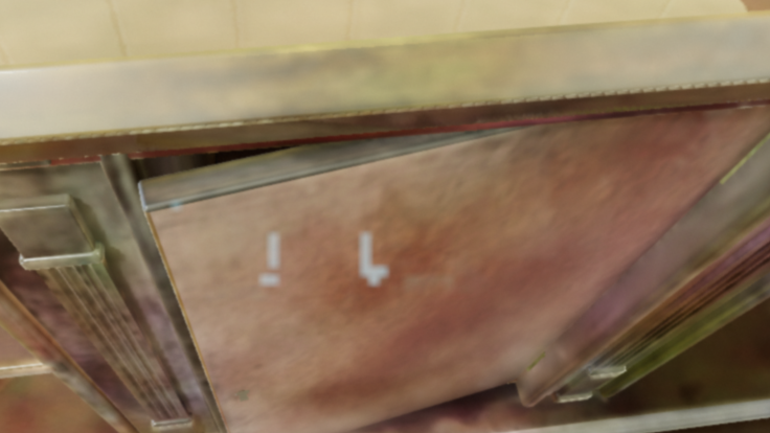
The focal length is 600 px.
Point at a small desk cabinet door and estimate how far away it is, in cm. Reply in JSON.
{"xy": [291, 274], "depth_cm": 13.8}
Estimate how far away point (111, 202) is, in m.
0.123
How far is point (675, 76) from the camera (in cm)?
9.2
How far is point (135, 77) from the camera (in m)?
0.084
